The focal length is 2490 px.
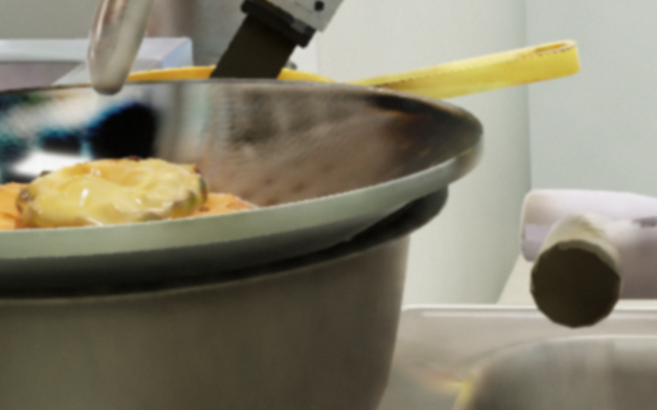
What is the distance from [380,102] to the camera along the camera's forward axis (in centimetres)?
110.6

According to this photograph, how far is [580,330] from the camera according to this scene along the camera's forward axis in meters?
1.287

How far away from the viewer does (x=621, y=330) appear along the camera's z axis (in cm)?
128.4

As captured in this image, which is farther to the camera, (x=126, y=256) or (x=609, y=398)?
(x=609, y=398)

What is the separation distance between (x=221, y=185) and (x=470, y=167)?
17.5cm

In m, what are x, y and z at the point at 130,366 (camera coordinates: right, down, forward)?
(-0.072, 0.059, 0.914)

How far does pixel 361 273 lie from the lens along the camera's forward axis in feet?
3.144

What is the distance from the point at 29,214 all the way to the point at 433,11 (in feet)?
7.362

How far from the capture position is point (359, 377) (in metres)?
0.980

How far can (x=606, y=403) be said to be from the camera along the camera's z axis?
4.177 feet

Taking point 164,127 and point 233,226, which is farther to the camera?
point 164,127

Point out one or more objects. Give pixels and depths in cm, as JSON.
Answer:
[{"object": "yellow scoop", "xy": [513, 70], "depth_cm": 122.4}]

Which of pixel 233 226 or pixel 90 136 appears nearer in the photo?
pixel 233 226

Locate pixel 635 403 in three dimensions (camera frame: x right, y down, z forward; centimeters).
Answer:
(15.6, 10.1, 127.1)

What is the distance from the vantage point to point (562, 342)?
1273mm

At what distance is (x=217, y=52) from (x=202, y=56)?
0.015m

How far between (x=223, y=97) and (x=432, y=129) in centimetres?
13.2

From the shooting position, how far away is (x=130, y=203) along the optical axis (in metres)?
1.016
